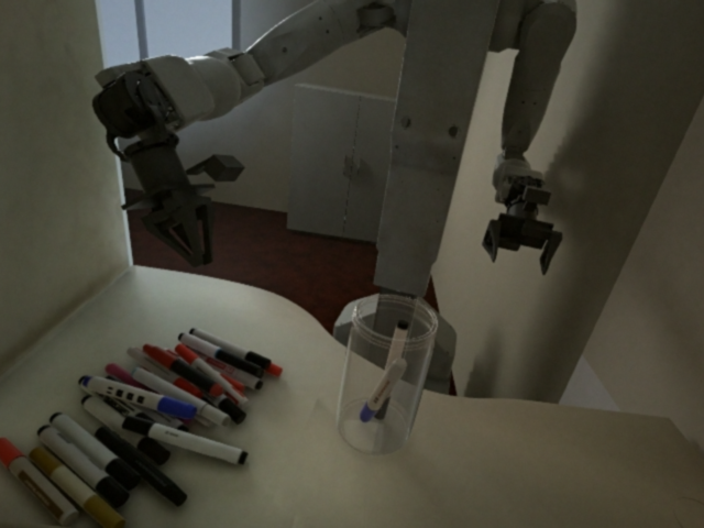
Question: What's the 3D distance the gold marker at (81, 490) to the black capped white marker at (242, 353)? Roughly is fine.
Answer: 22 centimeters

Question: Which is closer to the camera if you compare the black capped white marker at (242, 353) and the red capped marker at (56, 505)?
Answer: The red capped marker

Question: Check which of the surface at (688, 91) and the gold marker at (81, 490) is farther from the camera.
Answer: The surface at (688, 91)

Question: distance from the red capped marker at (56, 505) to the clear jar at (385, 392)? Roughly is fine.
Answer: 32 centimeters

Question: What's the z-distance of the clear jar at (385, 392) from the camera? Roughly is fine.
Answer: 43 centimeters

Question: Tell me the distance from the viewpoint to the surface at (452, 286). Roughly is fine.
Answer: 222 centimeters

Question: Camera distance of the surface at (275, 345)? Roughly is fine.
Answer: 65 centimeters

